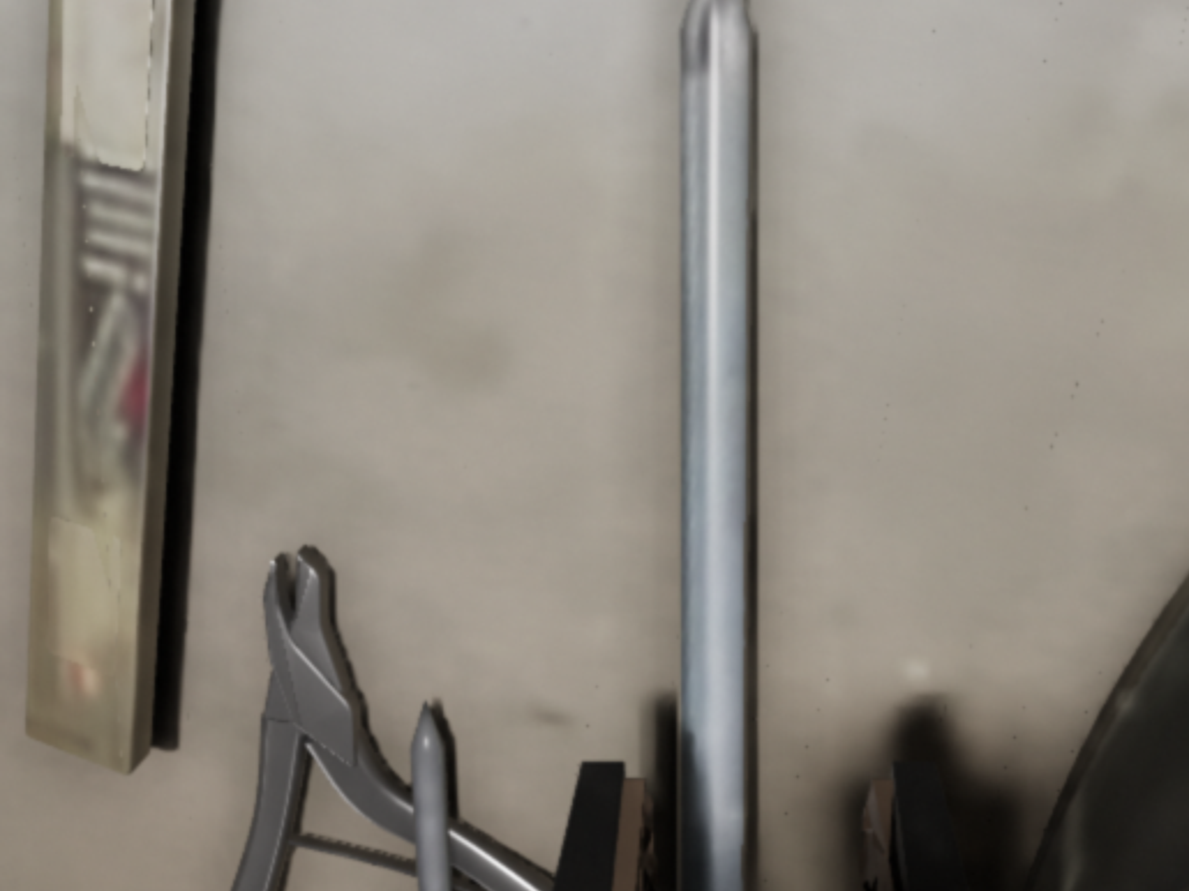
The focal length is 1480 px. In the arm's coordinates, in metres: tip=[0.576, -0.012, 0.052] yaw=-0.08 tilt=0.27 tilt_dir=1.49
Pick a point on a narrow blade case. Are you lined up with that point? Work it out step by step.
Narrow blade case: pixel (114, 393)
Where the gripper would land: (754, 739)
Offset right in the picture ≈ -0.067 m
Offset up in the picture ≈ 0.045 m
Picture right, in the arm's axes = (cos(yaw), sin(yaw)) = (cos(-0.08), sin(-0.08)) = (0.997, -0.080)
Picture up, in the arm's axes = (-sin(yaw), cos(yaw)) = (0.080, 0.997)
Move = offset right * picture right + offset up * picture up = -0.067 * (0.997, -0.080) + 0.045 * (0.080, 0.997) = (-0.063, 0.050) m
Goal = tip + move = (0.576, -0.012) + (-0.063, 0.050) = (0.513, 0.038) m
Distance to move = sqrt((-0.063)^2 + 0.050^2) = 0.080 m
Lined up (within 0.02 m)? 0.080 >= 0.02, so no
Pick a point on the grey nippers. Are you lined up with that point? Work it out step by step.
Grey nippers: pixel (308, 700)
Where the gripper would land: (754, 739)
Offset right in the picture ≈ -0.051 m
Offset up in the picture ≈ 0.008 m
Picture right, in the arm's axes = (cos(yaw), sin(yaw)) = (cos(-0.08), sin(-0.08)) = (0.997, -0.080)
Picture up, in the arm's axes = (-sin(yaw), cos(yaw)) = (0.080, 0.997)
Move = offset right * picture right + offset up * picture up = -0.051 * (0.997, -0.080) + 0.008 * (0.080, 0.997) = (-0.050, 0.012) m
Goal = tip + move = (0.576, -0.012) + (-0.050, 0.012) = (0.526, 0.000) m
Distance to move = sqrt((-0.050)^2 + 0.012^2) = 0.051 m
Lined up (within 0.02 m)? 0.051 >= 0.02, so no
